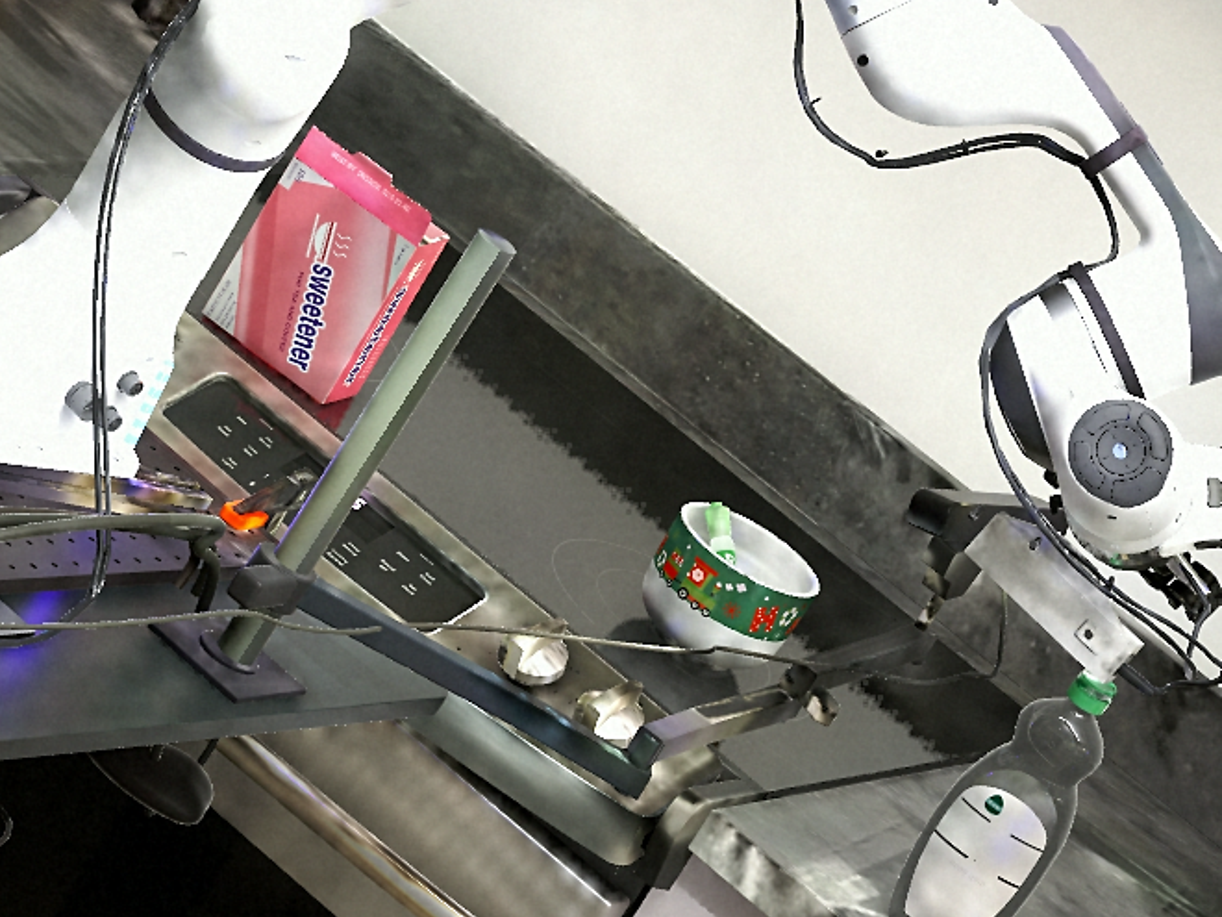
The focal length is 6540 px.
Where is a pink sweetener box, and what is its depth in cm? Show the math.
Position in the image: (315, 249)
Edge pixels: (271, 366), (386, 171)
Apparent size = sqrt((386 - 271)^2 + (366 - 171)^2) = 226 px
True size: about 18.1 cm
Depth = focal length * true size / apparent size = 6540 * 18.1 / 226 = 523.8 cm
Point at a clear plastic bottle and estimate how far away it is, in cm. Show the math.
Position in the image: (1019, 819)
Edge pixels: (948, 792), (1053, 862)
Apparent size = sqrt((1053 - 948)^2 + (862 - 792)^2) = 126 px
True size: about 9.0 cm
Depth = focal length * true size / apparent size = 6540 * 9.0 / 126 = 467.1 cm
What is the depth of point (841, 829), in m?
4.833
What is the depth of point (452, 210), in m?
5.565
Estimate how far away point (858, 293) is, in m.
5.395
